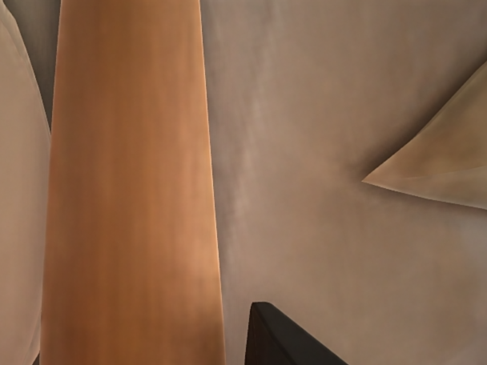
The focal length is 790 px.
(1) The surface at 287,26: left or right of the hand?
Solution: right
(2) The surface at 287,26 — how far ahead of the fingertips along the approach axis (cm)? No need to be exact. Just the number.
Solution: 4
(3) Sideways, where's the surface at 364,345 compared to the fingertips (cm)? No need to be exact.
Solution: 5 to the right
